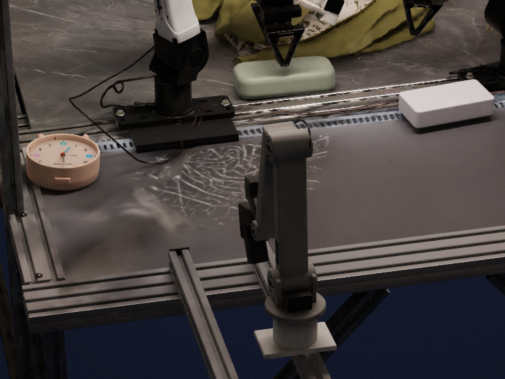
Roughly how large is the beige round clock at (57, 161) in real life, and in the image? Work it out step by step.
True size ≈ 11.8 cm
Opposite edges: (25, 161), (99, 161)
Size in the image = 99 - 25 = 74 px
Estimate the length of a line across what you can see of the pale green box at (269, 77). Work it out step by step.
True size ≈ 17.5 cm
Opposite edges: (233, 81), (334, 72)
Size in the image = √((334 - 233)² + (81 - 72)²) = 101 px
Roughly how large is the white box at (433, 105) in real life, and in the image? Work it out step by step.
True size ≈ 15.8 cm
Opposite edges: (400, 111), (493, 95)
Size in the image = √((493 - 400)² + (111 - 95)²) = 94 px
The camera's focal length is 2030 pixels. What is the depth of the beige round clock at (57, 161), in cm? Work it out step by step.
Distance from the camera = focal length · true size / size in the image = 2030 · 11.8 / 74 = 323.7 cm
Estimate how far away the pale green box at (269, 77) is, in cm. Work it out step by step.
Distance from the camera = focal length · true size / size in the image = 2030 · 17.5 / 101 = 351.7 cm
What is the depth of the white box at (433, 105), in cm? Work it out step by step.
Distance from the camera = focal length · true size / size in the image = 2030 · 15.8 / 94 = 341.2 cm
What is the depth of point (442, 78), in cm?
356.1
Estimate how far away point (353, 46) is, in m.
3.651
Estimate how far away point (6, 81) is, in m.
3.062
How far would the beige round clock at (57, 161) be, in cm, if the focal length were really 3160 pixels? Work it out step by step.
Distance from the camera = focal length · true size / size in the image = 3160 · 11.8 / 74 = 503.9 cm
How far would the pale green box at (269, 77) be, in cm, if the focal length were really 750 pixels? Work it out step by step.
Distance from the camera = focal length · true size / size in the image = 750 · 17.5 / 101 = 130.0 cm
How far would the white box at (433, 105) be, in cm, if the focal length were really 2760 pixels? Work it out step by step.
Distance from the camera = focal length · true size / size in the image = 2760 · 15.8 / 94 = 463.9 cm
